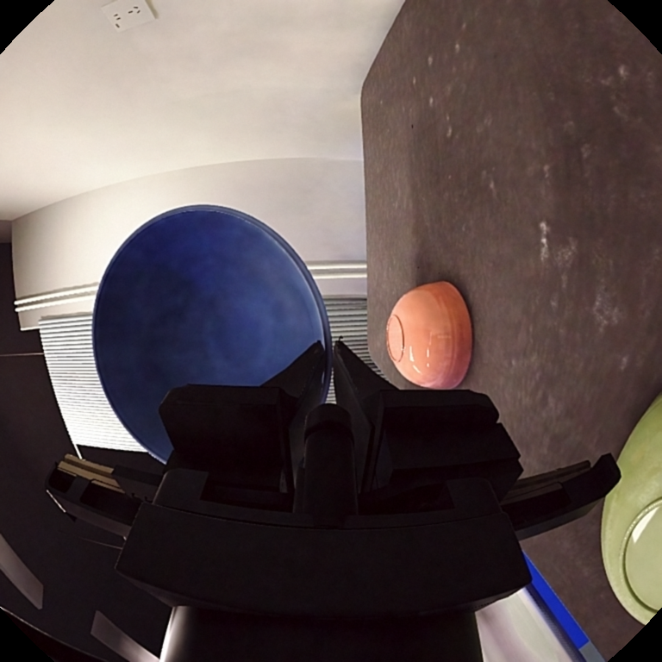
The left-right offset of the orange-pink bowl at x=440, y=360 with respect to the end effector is thirteen centimetres right.
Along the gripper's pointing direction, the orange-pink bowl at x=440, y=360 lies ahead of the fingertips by sixteen centimetres.
